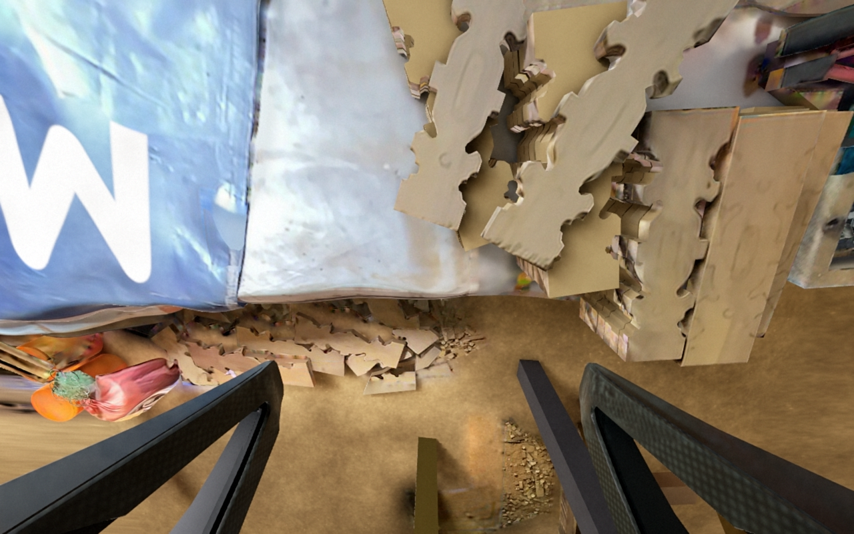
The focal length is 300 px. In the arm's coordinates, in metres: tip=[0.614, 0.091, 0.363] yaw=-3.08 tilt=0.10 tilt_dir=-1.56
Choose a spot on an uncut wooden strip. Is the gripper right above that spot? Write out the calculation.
Uncut wooden strip: pixel (723, 286)
Where the gripper would land: (430, 223)
Gap right in the picture ≈ 0.275 m
Gap up in the picture ≈ -0.046 m
Picture right, in the arm's axes = (cos(yaw), sin(yaw)) = (cos(-3.08), sin(-3.08)) = (-0.998, -0.062)
Picture up, in the arm's axes = (-sin(yaw), cos(yaw)) = (0.062, -0.998)
Move = gap right · picture right + gap up · picture up = 0.275 · (-0.998, -0.062) + (-0.046) · (0.062, -0.998) = (-0.277, 0.029) m
Goal = tip + move = (0.614, 0.091) + (-0.277, 0.029) = (0.337, 0.120) m
Length of the move = √((-0.277)² + 0.029²) = 0.279 m
Lined up (within 0.02 m)? 0.279 ≥ 0.02, so no
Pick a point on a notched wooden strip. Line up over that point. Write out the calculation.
Notched wooden strip: pixel (659, 262)
Where the gripper would land: (430, 223)
Gap right in the picture ≈ 0.209 m
Gap up in the picture ≈ -0.022 m
Picture right, in the arm's axes = (cos(yaw), sin(yaw)) = (cos(-3.08), sin(-3.08)) = (-0.998, -0.062)
Picture up, in the arm's axes = (-sin(yaw), cos(yaw)) = (0.062, -0.998)
Move = gap right · picture right + gap up · picture up = 0.209 · (-0.998, -0.062) + (-0.022) · (0.062, -0.998) = (-0.210, 0.009) m
Goal = tip + move = (0.614, 0.091) + (-0.210, 0.009) = (0.404, 0.100) m
Length of the move = √((-0.210)² + 0.009²) = 0.210 m
Lined up before the move (within 0.02 m)? 0.210 ≥ 0.02, so no
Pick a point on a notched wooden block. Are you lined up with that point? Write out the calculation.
Notched wooden block: pixel (569, 51)
Where the gripper would land: (430, 223)
Gap right in the picture ≈ 0.104 m
Gap up in the picture ≈ 0.143 m
Picture right, in the arm's axes = (cos(yaw), sin(yaw)) = (cos(-3.08), sin(-3.08)) = (-0.998, -0.062)
Picture up, in the arm's axes = (-sin(yaw), cos(yaw)) = (0.062, -0.998)
Move = gap right · picture right + gap up · picture up = 0.104 · (-0.998, -0.062) + 0.143 · (0.062, -0.998) = (-0.095, -0.149) m
Goal = tip + move = (0.614, 0.091) + (-0.095, -0.149) = (0.519, -0.058) m
Length of the move = √((-0.095)² + (-0.149)²) = 0.177 m
Lined up (within 0.02 m)? 0.177 ≥ 0.02, so no
